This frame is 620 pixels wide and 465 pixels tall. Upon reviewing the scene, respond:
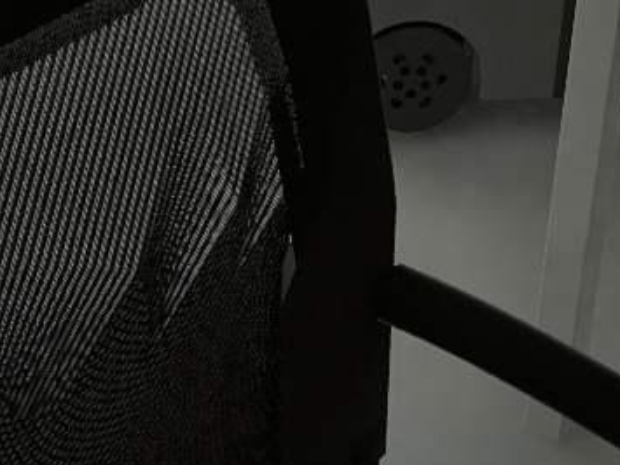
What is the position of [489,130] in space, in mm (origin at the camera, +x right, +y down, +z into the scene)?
(209, -119, 2284)

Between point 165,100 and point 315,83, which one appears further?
point 315,83

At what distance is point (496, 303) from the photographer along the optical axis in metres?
2.017

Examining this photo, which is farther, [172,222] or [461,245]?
[461,245]

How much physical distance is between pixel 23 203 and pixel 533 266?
49.58 inches

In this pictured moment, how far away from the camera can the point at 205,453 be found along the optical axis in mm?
1023

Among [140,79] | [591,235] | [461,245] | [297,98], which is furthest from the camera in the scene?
[461,245]

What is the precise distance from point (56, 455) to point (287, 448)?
0.610 ft

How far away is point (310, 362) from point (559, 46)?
1.216 meters

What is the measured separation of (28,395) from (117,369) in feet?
0.195

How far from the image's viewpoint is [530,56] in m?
2.209

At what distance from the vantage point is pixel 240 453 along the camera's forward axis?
105.3 cm

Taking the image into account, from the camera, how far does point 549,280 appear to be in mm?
1755

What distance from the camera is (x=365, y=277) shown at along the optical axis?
1.079 metres

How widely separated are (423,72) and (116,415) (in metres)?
1.321

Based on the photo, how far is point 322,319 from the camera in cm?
105.0

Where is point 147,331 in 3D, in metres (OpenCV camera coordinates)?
(-0.077, 0.047, 0.934)

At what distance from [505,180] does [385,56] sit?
0.634ft

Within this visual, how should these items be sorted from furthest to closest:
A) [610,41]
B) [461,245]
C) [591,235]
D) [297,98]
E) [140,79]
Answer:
[461,245], [591,235], [610,41], [297,98], [140,79]

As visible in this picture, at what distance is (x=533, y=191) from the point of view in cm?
218.4

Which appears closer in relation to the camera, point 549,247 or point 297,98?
point 297,98

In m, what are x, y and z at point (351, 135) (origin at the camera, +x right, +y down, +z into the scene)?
(0.022, -0.051, 1.032)

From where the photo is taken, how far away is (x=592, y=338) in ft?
6.480
